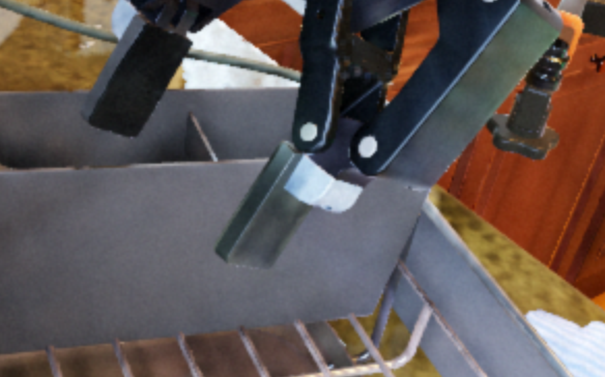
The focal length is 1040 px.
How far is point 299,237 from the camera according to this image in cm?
46.2

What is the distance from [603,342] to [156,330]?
0.806 feet

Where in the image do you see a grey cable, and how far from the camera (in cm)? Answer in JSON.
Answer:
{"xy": [96, 36], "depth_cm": 73.8}

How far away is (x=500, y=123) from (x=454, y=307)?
175 mm

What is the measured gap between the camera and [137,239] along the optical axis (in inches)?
16.86

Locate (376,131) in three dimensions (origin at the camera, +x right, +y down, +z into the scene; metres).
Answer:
(0.018, -0.014, 0.262)

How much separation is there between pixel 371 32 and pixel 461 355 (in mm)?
217

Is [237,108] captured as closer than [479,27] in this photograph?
No

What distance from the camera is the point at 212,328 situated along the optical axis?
0.49m

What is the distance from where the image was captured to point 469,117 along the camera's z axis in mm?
267

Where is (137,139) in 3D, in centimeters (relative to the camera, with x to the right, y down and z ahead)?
(-7.3, -2.2, 46.1)

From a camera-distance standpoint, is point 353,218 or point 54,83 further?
point 54,83

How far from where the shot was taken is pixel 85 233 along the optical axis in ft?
1.36

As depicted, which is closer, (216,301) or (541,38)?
(541,38)

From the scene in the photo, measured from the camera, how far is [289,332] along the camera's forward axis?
1.823 feet

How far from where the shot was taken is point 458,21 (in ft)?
0.83

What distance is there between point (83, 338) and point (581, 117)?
1330 millimetres

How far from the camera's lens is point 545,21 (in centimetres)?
26.0
